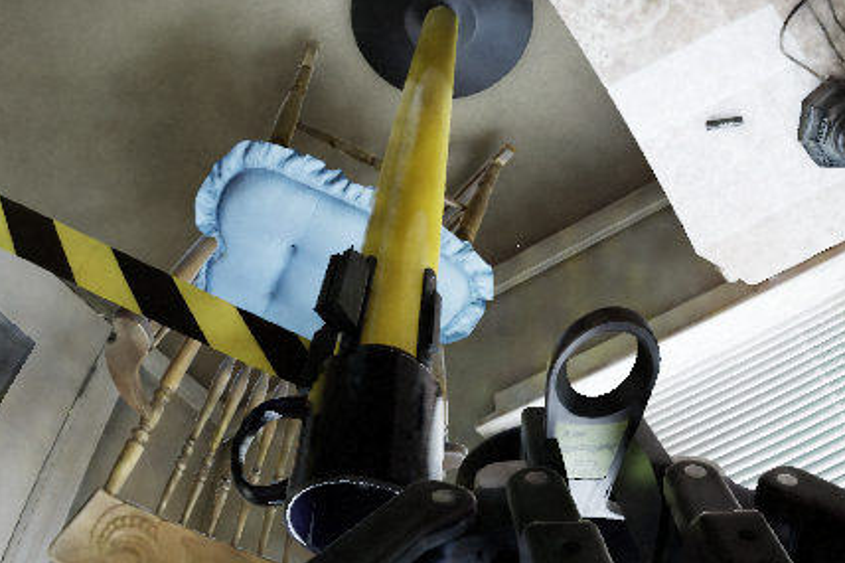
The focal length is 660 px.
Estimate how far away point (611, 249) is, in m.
1.350
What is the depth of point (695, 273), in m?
1.152
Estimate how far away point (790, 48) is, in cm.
66.2
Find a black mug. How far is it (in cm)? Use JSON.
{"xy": [401, 407], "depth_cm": 34.2}
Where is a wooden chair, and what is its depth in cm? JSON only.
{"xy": [168, 554], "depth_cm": 97.8}
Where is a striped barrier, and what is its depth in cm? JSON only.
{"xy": [255, 340], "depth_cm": 43.5}
